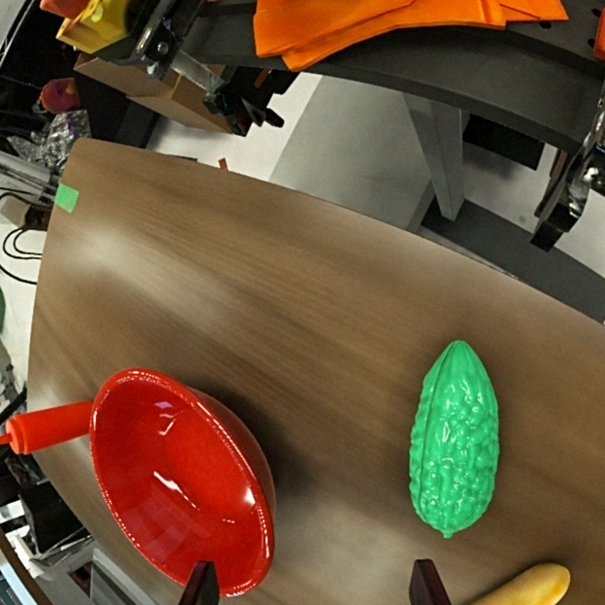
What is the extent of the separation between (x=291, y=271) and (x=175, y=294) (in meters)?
0.095

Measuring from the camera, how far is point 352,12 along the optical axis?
0.470 ft

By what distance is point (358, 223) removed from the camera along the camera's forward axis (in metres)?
0.189

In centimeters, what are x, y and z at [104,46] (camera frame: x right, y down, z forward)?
(-18.0, -23.2, 23.3)

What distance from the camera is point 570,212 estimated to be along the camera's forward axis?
13.8 cm

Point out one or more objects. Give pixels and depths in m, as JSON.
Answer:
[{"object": "green bumpy toy vegetable", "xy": [455, 429], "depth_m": 0.131}]

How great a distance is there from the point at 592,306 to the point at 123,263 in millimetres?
815

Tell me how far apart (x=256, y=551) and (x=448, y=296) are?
18.6 cm

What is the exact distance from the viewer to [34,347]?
36.7 centimetres

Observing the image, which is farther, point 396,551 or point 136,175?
point 136,175

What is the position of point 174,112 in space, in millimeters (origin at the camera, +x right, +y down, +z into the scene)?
(-406, -601, 979)

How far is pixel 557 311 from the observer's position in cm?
14.4

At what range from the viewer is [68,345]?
322 mm

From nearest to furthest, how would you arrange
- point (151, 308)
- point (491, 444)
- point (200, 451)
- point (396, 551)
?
point (491, 444) < point (396, 551) < point (200, 451) < point (151, 308)

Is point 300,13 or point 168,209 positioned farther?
point 168,209

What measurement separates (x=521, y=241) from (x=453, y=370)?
66.4cm

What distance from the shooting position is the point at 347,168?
71.2 centimetres

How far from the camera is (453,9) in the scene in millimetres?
119
